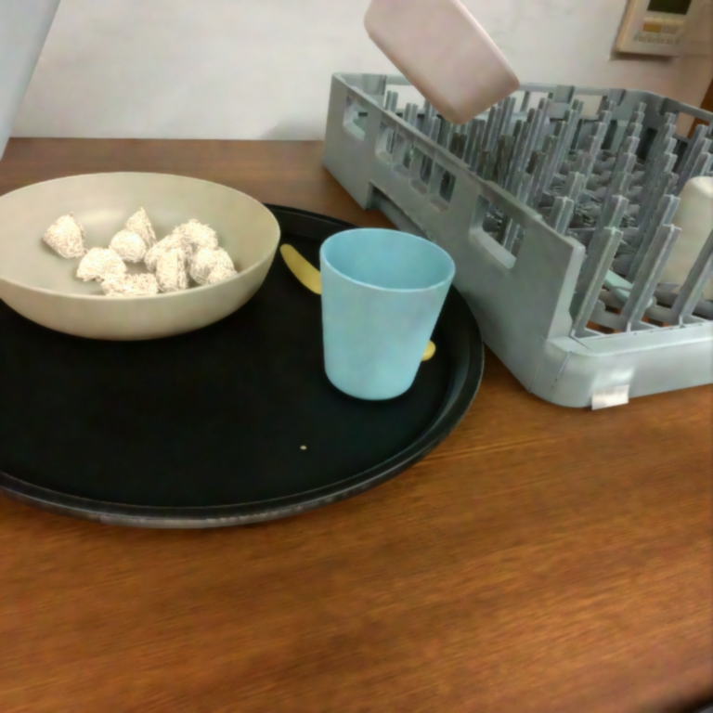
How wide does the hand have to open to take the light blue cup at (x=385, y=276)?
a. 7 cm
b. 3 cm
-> a
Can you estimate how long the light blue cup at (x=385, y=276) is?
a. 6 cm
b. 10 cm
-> b
